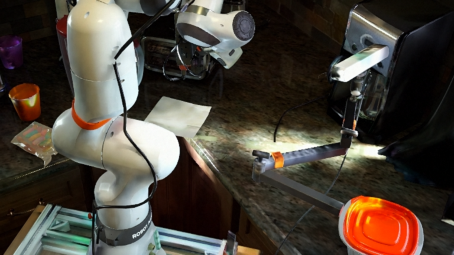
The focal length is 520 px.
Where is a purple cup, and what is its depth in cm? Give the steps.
Pixel: (11, 57)
Endpoints: (11, 34), (11, 69)
Size in the image = 69 − 34 = 35 px
Actual size ≈ 11.2 cm
Distance from the camera = focal length × actual size ÷ size in the image = 520 × 11.2 ÷ 35 = 166.4 cm
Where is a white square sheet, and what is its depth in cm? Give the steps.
Pixel: (184, 117)
Endpoints: (150, 111), (203, 123)
Size in the image = √((203 − 150)² + (123 − 111)²) = 54 px
Actual size ≈ 16.1 cm
Distance from the camera = focal length × actual size ÷ size in the image = 520 × 16.1 ÷ 54 = 155.0 cm
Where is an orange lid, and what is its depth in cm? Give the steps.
Pixel: (369, 221)
Endpoints: (343, 222), (419, 231)
Size in the image = √((419 − 343)² + (231 − 222)²) = 77 px
Actual size ≈ 15.9 cm
Distance from the camera = focal length × actual size ÷ size in the image = 520 × 15.9 ÷ 77 = 107.4 cm
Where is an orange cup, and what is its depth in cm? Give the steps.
Pixel: (19, 97)
Endpoints: (23, 83), (25, 120)
Size in the image = √((25 − 23)² + (120 − 83)²) = 37 px
Actual size ≈ 10.6 cm
Distance from the camera = focal length × actual size ÷ size in the image = 520 × 10.6 ÷ 37 = 149.0 cm
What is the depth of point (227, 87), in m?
1.624
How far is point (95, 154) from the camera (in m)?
0.972
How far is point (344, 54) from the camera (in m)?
1.425
